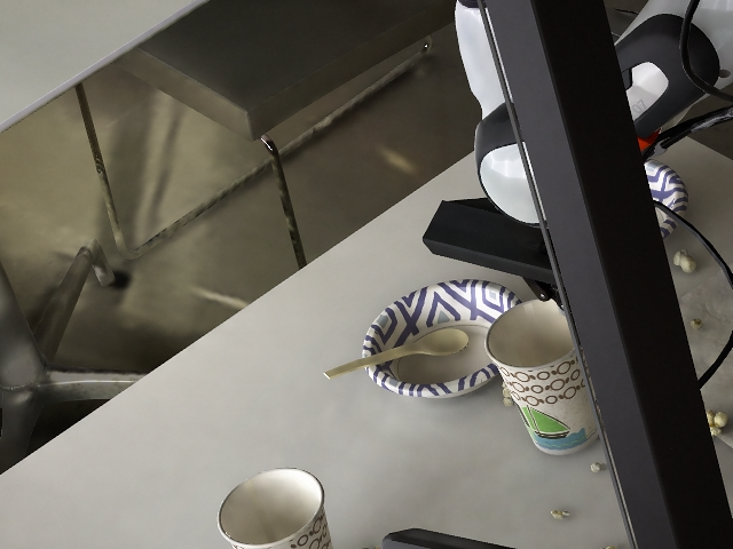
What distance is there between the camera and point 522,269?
2.142 metres

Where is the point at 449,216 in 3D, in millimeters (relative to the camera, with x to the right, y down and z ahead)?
(62, -43, 2188)

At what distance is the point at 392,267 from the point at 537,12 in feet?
5.061

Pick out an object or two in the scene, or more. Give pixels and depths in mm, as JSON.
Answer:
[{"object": "chair", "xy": [269, 57], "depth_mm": 3570}, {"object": "spoon", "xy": [457, 340], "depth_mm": 2607}]

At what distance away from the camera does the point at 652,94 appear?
1.908 metres

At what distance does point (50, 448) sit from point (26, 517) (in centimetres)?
8.8

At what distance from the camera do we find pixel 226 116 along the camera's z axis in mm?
3517

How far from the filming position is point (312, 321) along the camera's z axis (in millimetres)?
2689

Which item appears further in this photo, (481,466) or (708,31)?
(481,466)

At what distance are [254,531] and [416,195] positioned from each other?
52.3 centimetres

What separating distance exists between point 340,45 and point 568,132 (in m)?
2.358

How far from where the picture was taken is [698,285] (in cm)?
258.5

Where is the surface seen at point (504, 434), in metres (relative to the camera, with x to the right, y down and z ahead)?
(0.118, 0.137, 2.500)

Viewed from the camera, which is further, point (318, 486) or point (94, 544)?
point (94, 544)

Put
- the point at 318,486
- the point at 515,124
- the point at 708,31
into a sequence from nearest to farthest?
the point at 515,124 → the point at 708,31 → the point at 318,486

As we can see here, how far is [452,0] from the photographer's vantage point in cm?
363.4

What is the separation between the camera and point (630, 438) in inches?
52.92

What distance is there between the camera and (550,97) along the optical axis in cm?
121.4
